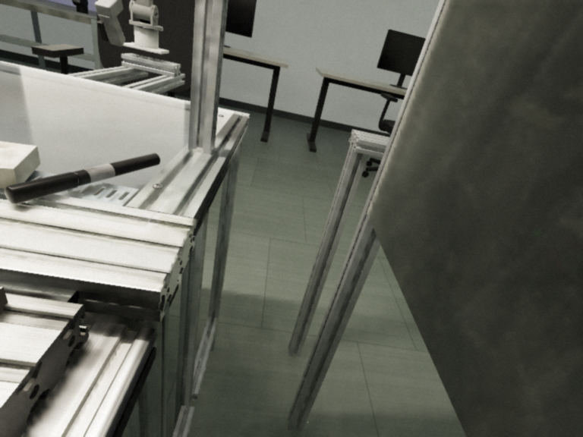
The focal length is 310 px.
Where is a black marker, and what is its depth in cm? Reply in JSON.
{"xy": [23, 190], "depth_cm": 23.5}
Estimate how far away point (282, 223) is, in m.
1.82
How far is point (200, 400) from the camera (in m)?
0.88
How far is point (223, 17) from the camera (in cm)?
35.3
